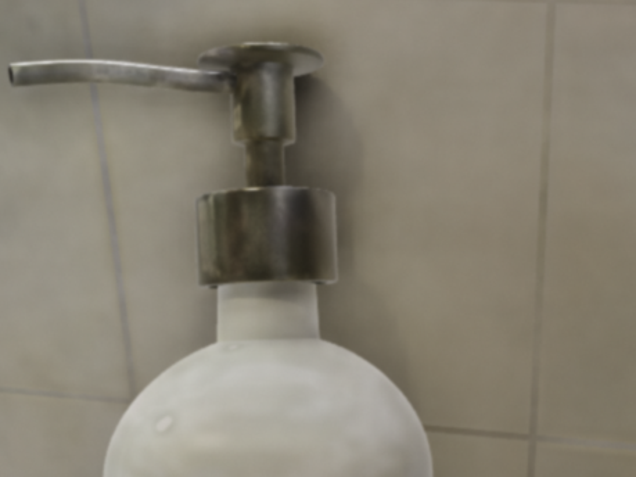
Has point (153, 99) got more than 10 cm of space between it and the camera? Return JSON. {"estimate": true}
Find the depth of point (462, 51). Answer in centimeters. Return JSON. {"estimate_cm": 24.1}
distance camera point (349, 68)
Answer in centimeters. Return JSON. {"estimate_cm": 24.9}
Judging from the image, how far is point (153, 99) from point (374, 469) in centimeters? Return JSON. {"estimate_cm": 11.1}
